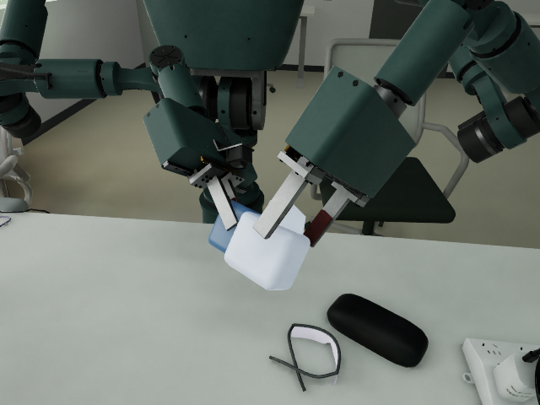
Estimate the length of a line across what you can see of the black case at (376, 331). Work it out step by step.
True span ~ 5.7 cm
Endpoints: (367, 348), (388, 310)
Span in the image = sqrt((388 - 367)**2 + (348 - 310)**2) = 43 px
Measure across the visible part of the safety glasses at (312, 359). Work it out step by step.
True span ~ 7.2 cm
Endpoints: (287, 341), (336, 376)
Span in the image = sqrt((336 - 287)**2 + (376 - 341)**2) = 60 px
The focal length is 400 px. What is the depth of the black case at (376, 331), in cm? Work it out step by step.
Depth = focal length * true span / span in the image = 400 * 5.7 / 43 = 53.0 cm
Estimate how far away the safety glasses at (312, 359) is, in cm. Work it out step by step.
Depth = focal length * true span / span in the image = 400 * 7.2 / 60 = 48.0 cm
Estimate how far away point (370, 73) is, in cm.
169.5
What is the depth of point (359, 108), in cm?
30.8
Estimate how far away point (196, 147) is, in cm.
44.8
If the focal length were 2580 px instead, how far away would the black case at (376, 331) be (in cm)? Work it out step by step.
Depth = focal length * true span / span in the image = 2580 * 5.7 / 43 = 342.0 cm
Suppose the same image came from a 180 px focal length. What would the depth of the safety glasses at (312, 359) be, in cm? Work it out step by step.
Depth = focal length * true span / span in the image = 180 * 7.2 / 60 = 21.6 cm
